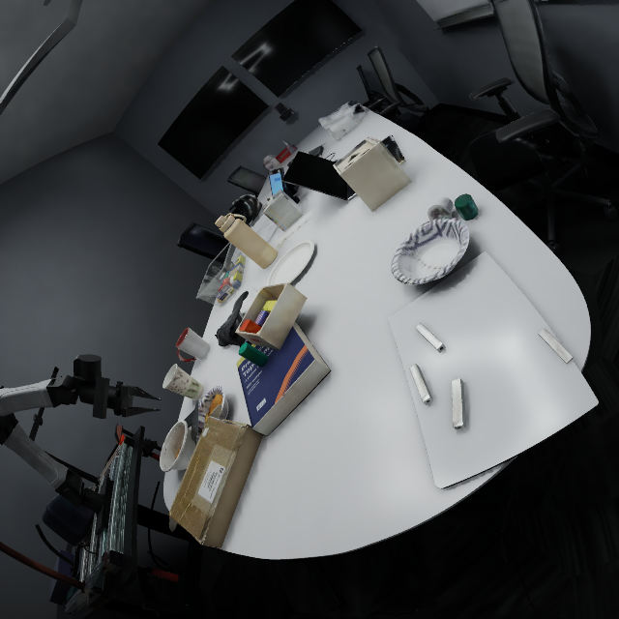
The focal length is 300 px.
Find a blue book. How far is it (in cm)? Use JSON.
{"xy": [284, 368], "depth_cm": 56.9}
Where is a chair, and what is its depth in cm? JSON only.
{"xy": [545, 142], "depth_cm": 70.8}
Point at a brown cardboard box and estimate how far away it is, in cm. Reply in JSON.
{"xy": [208, 463], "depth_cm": 52.1}
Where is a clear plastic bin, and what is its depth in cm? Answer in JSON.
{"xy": [223, 280], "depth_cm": 120.3}
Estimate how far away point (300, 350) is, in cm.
56.6
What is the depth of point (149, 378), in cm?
196.2
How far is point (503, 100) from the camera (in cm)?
102.9
